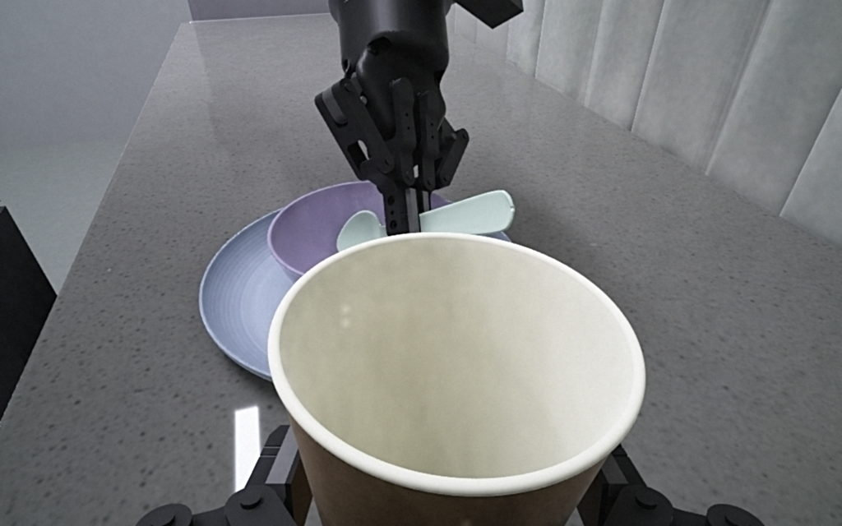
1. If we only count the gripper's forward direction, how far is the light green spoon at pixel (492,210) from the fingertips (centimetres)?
13.2
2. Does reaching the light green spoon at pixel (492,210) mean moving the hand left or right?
right
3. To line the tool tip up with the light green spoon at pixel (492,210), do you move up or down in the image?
up
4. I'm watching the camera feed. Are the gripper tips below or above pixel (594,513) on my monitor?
above
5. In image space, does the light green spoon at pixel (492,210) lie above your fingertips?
yes
